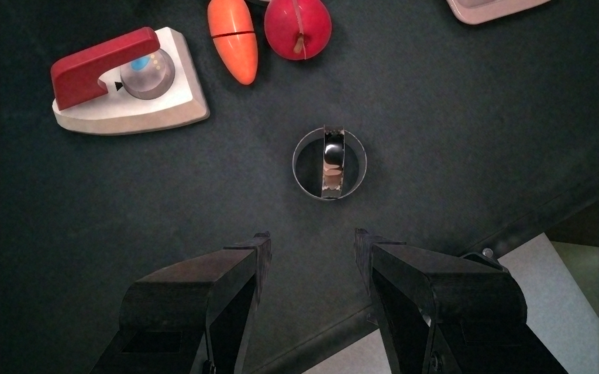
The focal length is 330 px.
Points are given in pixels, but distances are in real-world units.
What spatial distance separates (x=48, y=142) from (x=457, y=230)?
35.7cm

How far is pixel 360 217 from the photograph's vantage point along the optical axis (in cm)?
27.8

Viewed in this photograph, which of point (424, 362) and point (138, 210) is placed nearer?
point (424, 362)

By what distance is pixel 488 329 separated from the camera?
70 mm

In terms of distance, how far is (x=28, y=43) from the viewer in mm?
299

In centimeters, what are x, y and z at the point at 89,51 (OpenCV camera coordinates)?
(-13.7, -8.8, 21.7)

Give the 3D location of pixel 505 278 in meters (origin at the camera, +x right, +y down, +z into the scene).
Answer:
(0.047, 0.021, 0.075)

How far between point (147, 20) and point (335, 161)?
224 mm

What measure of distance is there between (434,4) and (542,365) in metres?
0.305

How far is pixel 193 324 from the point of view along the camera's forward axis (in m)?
0.075

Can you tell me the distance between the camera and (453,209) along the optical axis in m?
0.276

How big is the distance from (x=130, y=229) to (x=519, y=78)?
1.162ft

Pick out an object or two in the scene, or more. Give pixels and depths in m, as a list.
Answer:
- red toy apple [295,22]: 0.241 m
- orange carrot [238,24]: 0.258 m
- steel biscuit cutter [337,144]: 0.209 m

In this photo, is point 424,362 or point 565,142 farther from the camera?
point 565,142

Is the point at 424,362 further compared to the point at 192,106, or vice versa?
the point at 192,106

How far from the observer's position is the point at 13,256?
0.938ft

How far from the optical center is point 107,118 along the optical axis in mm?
262

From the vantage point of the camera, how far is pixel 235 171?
0.285 meters
